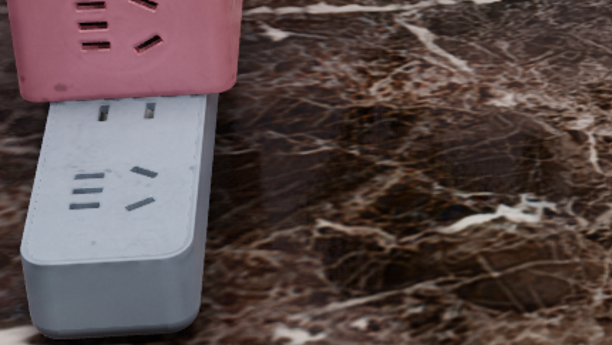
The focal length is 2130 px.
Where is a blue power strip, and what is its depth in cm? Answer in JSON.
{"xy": [137, 257], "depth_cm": 52.9}
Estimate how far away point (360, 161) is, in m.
0.61
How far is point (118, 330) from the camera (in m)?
0.54
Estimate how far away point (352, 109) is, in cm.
63.2
